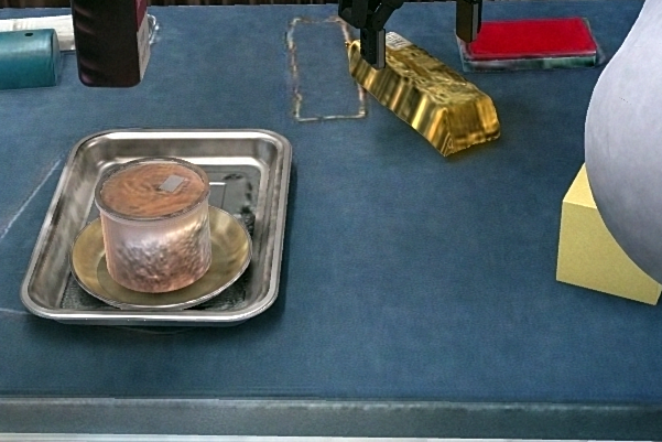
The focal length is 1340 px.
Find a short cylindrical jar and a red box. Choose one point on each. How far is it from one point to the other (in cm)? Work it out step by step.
Short cylindrical jar: at (160, 248), depth ≈ 93.7 cm
Red box: at (576, 51), depth ≈ 121.4 cm
Offset across the image ≈ 39.8 cm
Depth offset = 121.4 - 93.7 = 27.7 cm
Straight-line distance = sqrt(offset across the image^2 + depth offset^2) = sqrt(39.8^2 + 27.7^2) = 48.5 cm
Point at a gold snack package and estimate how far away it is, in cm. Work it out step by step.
Location: (424, 106)
Opposite edges: (398, 117), (443, 64)
Apparent span = sqrt((443 - 398)^2 + (117 - 64)^2) = 70 px
True span ≈ 5.9 cm
Distance = focal length * true span / apparent span = 1340 * 5.9 / 70 = 112.9 cm
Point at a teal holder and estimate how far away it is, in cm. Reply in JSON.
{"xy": [6, 68], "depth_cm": 124.3}
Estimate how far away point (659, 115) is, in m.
0.436
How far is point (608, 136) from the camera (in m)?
0.456
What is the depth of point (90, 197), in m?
1.081
